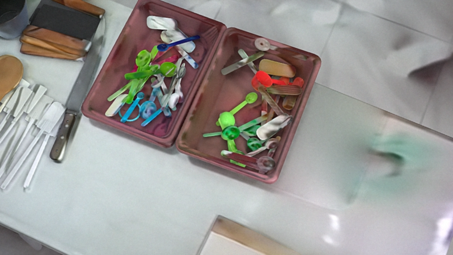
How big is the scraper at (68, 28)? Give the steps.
Real span ≈ 15.4 cm
Edge pixels: (34, 19), (92, 35)
Span in pixels = √((92 − 34)² + (35 − 19)²) = 60 px
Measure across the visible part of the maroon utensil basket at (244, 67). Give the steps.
Real span ≈ 23.9 cm
Edge pixels: (199, 85), (299, 123)
Span in pixels = √((299 − 199)² + (123 − 85)²) = 107 px
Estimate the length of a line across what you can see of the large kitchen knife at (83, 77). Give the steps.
Real span ≈ 37.1 cm
Edge pixels: (54, 160), (104, 21)
Span in pixels = √((104 − 54)² + (160 − 21)²) = 148 px
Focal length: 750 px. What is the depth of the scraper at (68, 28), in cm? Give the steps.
Distance from the camera = focal length × real span / span in pixels = 750 × 15.4 / 60 = 192.5 cm
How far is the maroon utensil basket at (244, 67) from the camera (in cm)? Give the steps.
Distance from the camera = focal length × real span / span in pixels = 750 × 23.9 / 107 = 167.5 cm
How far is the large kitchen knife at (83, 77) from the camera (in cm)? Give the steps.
Distance from the camera = focal length × real span / span in pixels = 750 × 37.1 / 148 = 188.0 cm
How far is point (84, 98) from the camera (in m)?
1.783
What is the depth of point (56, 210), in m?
1.695
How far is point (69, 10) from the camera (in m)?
1.879
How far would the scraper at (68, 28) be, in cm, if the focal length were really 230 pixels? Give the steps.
Distance from the camera = focal length × real span / span in pixels = 230 × 15.4 / 60 = 59.0 cm
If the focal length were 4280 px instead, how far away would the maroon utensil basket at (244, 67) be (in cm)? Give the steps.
Distance from the camera = focal length × real span / span in pixels = 4280 × 23.9 / 107 = 956.0 cm
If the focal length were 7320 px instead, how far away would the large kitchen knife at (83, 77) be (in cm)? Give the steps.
Distance from the camera = focal length × real span / span in pixels = 7320 × 37.1 / 148 = 1834.9 cm
